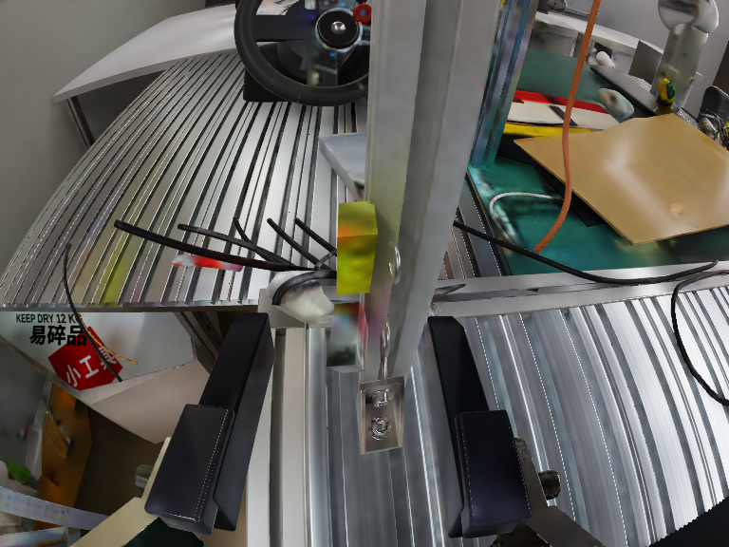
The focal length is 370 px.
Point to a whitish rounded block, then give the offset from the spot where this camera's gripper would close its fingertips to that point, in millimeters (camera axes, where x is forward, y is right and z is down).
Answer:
(627,110), offset (548, 628, -403)

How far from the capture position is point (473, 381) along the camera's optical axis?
77mm

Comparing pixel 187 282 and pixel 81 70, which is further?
pixel 81 70

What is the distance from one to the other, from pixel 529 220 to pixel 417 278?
13.18 inches

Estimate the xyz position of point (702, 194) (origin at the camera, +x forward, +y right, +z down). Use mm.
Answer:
(419, 568, -133)

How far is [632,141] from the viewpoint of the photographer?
53.2cm

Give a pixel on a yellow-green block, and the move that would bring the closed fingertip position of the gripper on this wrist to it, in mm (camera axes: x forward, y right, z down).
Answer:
(352, 247), offset (4, 2, -26)

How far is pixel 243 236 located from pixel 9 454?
1.226 m

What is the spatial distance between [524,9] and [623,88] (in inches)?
27.71

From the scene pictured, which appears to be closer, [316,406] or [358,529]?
[358,529]

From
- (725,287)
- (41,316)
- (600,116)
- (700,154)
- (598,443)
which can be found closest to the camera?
(598,443)

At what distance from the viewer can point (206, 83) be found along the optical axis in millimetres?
742

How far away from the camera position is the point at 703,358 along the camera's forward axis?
252 millimetres

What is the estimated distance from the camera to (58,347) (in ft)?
2.269

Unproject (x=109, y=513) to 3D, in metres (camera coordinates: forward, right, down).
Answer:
(0.707, -0.727, 0.684)

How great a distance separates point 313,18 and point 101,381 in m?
0.831

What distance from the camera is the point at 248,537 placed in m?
0.179

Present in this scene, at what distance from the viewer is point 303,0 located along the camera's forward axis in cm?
44.6

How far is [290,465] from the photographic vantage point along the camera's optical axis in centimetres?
21.1
